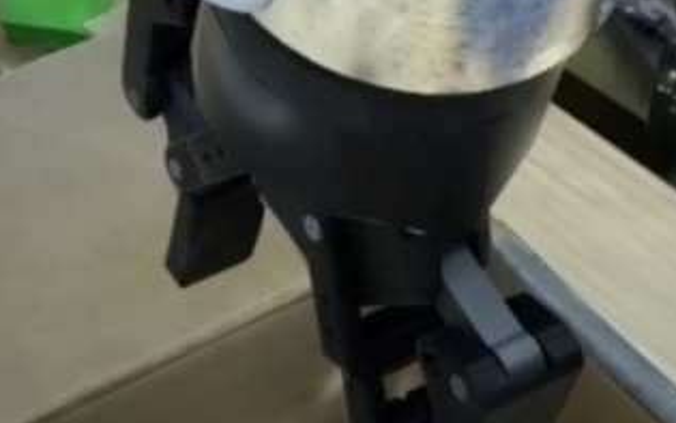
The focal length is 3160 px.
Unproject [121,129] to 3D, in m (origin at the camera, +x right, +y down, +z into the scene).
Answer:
(-0.060, -0.023, 0.875)

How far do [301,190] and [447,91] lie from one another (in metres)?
0.055

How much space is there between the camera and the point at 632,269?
3.196 ft

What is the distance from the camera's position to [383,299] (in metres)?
0.671

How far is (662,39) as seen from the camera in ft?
3.717

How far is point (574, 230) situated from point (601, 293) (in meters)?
0.028

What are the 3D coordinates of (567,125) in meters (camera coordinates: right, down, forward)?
(0.074, -0.028, 1.020)

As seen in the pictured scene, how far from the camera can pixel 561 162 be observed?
3.307 ft

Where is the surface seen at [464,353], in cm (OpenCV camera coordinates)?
(2.6, 2.9, 64.8)

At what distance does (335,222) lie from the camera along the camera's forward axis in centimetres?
66.7

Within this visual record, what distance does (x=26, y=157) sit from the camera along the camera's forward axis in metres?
0.867

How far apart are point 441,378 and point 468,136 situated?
0.059 metres

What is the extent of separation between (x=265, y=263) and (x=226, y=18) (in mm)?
211

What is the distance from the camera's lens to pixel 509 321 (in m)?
0.654

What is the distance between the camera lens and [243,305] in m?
0.811

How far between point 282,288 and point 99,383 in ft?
0.188

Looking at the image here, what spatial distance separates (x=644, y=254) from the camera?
0.979 m
